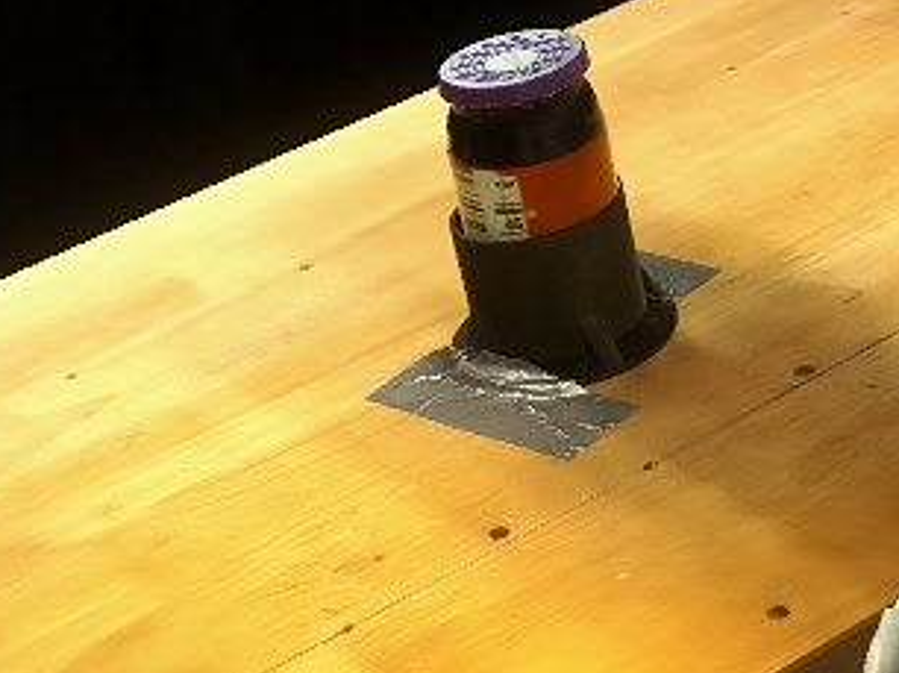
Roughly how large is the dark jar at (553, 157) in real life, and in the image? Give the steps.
Real size ≈ 7.1 cm
Opposite edges: (452, 181), (611, 145)
Size in pixels = sqrt((611 - 452)^2 + (181 - 145)^2) = 163 px
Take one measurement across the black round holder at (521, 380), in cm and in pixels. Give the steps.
Real size ≈ 10.8 cm
Opposite edges: (493, 438), (599, 212)
Size in pixels = sqrt((599 - 493)^2 + (438 - 212)^2) = 250 px
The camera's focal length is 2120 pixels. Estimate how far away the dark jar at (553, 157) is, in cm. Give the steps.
Distance = focal length * real size / size in pixels = 2120 * 7.1 / 163 = 92.3 cm
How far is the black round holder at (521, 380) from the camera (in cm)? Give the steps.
Distance = focal length * real size / size in pixels = 2120 * 10.8 / 250 = 91.6 cm
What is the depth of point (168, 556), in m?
0.893
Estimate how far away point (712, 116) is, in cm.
116.0
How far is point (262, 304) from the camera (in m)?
1.084
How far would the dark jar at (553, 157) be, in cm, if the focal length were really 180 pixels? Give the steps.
Distance = focal length * real size / size in pixels = 180 * 7.1 / 163 = 7.8 cm
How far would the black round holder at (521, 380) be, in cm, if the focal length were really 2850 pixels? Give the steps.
Distance = focal length * real size / size in pixels = 2850 * 10.8 / 250 = 123.1 cm
